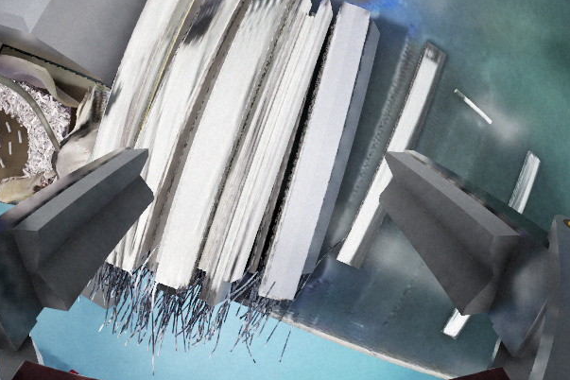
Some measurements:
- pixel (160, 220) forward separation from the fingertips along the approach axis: 4 inches
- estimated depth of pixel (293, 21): 9 inches
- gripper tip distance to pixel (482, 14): 16 inches
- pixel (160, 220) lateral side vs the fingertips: left
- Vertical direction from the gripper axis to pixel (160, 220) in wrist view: down
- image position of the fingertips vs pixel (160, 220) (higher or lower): higher
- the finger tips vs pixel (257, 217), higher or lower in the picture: higher
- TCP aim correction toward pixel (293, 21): right 1 inch; up 3 inches
